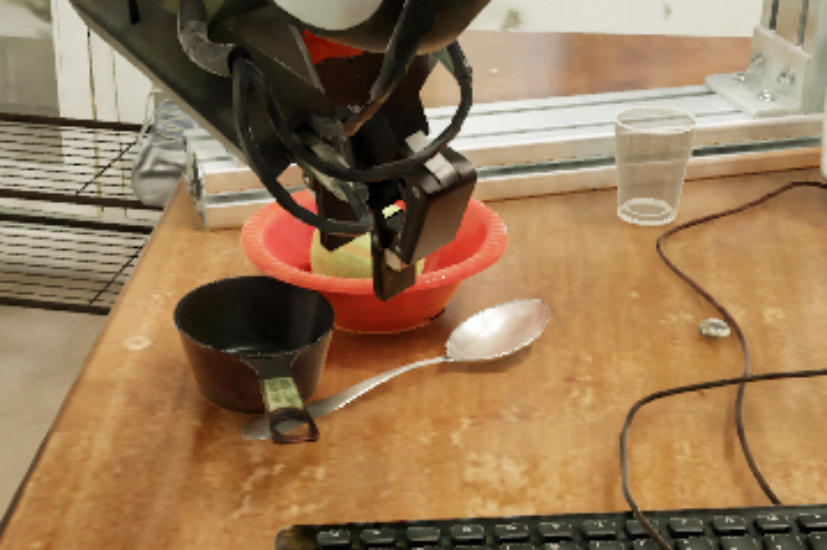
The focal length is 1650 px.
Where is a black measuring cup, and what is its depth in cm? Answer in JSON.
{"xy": [291, 325], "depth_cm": 88.8}
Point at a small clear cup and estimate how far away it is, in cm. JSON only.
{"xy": [639, 166], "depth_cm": 102.2}
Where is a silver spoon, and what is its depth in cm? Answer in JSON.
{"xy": [473, 341], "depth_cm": 90.2}
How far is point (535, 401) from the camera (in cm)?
85.2
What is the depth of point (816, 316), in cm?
93.6
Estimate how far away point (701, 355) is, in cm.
89.5
